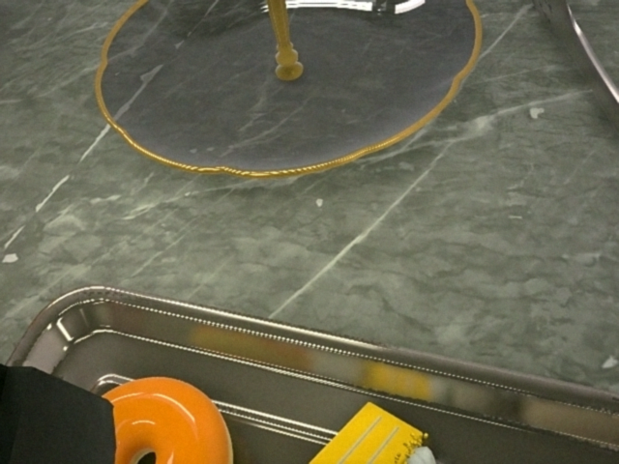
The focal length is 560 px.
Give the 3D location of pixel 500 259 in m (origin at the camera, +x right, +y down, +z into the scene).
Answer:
(0.095, 0.014, 0.279)

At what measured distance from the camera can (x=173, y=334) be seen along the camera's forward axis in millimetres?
272

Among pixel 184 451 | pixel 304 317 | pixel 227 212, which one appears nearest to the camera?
pixel 184 451

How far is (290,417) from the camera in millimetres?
245

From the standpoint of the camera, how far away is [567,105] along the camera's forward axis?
0.336 m

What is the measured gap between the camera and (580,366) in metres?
0.243

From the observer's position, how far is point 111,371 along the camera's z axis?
0.882 feet

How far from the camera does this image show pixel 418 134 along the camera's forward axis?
1.108 feet

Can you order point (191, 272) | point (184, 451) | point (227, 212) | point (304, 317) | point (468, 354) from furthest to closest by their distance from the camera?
point (227, 212)
point (191, 272)
point (304, 317)
point (468, 354)
point (184, 451)

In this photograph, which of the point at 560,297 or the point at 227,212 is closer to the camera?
the point at 560,297

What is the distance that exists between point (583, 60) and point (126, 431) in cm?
31.4

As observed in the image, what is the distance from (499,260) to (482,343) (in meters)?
0.047

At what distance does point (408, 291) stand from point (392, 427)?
0.234 feet

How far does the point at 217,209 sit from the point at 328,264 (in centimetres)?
7.7

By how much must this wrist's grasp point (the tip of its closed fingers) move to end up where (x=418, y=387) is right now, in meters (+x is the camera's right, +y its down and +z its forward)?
(0.034, 0.043, 0.154)

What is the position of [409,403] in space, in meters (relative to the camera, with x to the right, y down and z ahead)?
(0.043, 0.073, 0.241)

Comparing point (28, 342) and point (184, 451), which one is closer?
point (184, 451)

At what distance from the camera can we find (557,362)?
245mm

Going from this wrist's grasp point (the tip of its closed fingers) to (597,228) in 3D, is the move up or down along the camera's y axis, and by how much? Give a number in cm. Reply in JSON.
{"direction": "up", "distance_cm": 2.5}

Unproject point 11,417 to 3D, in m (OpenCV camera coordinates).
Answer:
(-0.032, 0.020, 0.060)

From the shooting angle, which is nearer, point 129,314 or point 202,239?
point 129,314

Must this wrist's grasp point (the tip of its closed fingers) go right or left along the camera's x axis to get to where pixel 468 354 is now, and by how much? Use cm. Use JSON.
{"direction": "right", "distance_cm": 5.9}

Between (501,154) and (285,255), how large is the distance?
0.136 meters

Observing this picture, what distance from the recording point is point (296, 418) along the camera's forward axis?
0.801 ft

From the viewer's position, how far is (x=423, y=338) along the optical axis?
260 millimetres

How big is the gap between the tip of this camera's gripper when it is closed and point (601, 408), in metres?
0.173

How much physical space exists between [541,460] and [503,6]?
12.32 inches
